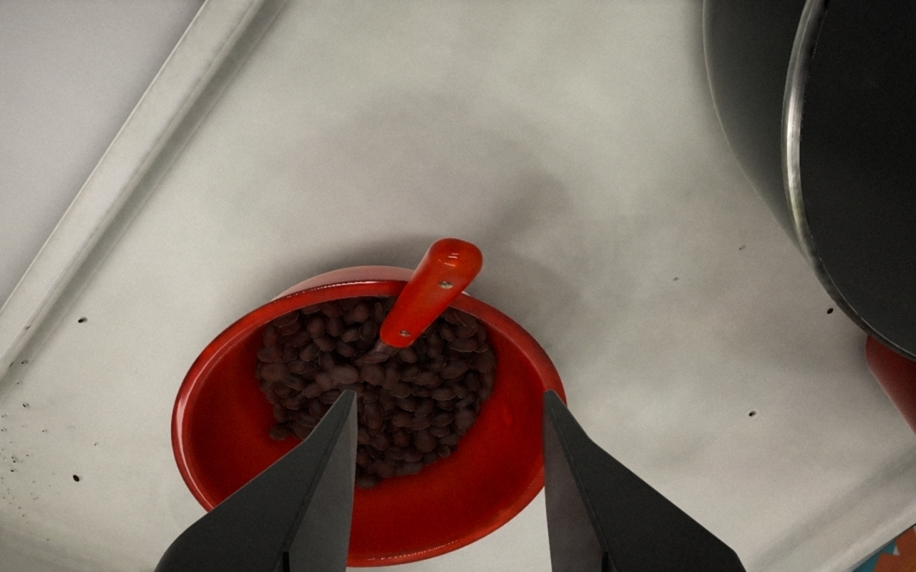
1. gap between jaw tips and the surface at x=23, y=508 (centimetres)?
33.3 cm
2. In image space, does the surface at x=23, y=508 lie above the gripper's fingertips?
no
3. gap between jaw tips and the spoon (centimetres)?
8.3 cm
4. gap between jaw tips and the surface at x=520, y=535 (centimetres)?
31.1 cm
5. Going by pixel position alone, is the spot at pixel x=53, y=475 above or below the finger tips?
below
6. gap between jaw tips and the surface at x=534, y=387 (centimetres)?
17.2 cm
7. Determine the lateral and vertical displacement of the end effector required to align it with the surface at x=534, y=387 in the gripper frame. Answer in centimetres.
right: 3.5 cm, then down: 5.7 cm
